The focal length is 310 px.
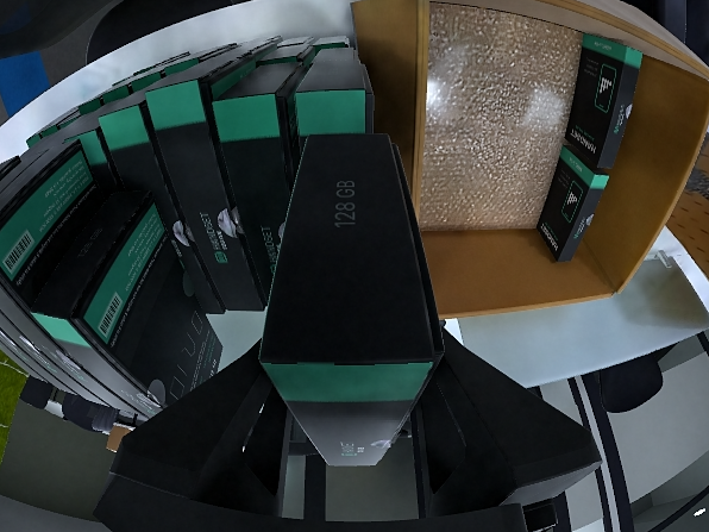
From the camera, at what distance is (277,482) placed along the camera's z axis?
0.079 metres

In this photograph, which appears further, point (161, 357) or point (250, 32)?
point (250, 32)

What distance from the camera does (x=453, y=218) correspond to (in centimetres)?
58.6

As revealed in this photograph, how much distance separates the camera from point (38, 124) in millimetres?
375

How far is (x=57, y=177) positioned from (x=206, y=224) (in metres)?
0.111

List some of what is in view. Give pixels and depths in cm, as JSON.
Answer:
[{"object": "black box", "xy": [596, 68], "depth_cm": 30.9}]

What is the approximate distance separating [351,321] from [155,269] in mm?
177

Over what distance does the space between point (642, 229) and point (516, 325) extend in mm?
326

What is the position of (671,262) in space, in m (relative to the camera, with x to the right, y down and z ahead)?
(1.026, -0.005, 0.650)

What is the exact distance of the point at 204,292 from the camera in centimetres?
25.4

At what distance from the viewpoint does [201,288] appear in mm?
250

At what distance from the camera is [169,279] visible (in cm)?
20.3

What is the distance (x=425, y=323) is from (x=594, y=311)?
2.501ft

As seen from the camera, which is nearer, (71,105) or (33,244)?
(33,244)

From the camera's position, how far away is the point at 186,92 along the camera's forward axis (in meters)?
0.135

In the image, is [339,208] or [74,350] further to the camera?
[74,350]

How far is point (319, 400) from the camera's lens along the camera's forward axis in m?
0.078

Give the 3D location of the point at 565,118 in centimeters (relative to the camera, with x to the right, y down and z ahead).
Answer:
(36.8, -25.5, 42.0)
